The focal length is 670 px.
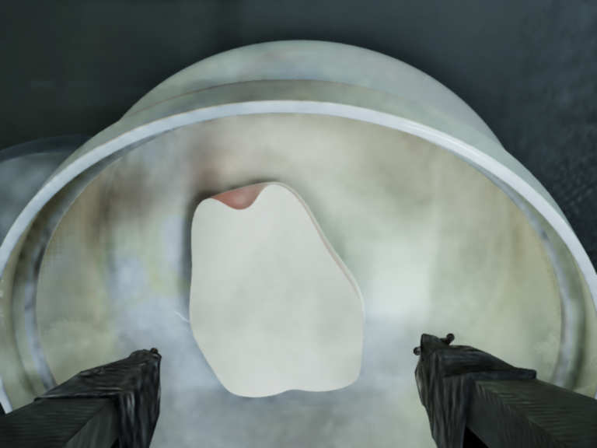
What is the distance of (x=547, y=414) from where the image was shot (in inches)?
3.76

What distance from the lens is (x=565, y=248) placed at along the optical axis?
0.118 m

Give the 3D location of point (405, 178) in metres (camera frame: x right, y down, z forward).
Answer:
(0.026, -0.011, 0.164)

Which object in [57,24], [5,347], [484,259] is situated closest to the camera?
[5,347]

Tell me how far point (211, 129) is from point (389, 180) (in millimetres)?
45

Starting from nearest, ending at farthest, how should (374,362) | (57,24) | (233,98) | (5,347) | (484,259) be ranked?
(233,98), (5,347), (57,24), (484,259), (374,362)

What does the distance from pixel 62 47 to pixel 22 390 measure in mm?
77

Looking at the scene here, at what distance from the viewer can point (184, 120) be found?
9.9cm

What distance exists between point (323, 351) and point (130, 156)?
6.6cm

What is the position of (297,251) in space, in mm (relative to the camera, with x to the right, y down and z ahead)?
(0, 6, 155)

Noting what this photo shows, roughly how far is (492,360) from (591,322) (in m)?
0.019

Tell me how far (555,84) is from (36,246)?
117 mm

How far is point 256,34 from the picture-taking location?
0.496 feet

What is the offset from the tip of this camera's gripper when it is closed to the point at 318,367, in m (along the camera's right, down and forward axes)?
(0.007, 0.006, 0.017)

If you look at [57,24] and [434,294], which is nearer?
[57,24]

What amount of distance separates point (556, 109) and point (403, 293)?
6.1 centimetres

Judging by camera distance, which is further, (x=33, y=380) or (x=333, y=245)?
(x=333, y=245)

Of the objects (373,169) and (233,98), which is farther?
(373,169)

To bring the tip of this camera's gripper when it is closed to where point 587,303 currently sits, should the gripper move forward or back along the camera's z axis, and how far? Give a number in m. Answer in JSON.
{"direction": "back", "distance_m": 0.024}

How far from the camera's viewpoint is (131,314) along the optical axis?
7.14 inches

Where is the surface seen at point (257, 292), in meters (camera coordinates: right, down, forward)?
(-0.010, 0.016, 0.161)

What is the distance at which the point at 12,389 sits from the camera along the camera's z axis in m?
0.133

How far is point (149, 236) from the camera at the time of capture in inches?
6.94

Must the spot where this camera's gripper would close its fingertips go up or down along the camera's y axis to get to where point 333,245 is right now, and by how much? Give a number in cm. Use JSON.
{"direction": "up", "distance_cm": 2.3}

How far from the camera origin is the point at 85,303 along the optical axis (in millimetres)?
162

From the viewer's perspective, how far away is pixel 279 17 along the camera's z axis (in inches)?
5.86

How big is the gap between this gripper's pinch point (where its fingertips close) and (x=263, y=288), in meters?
0.021
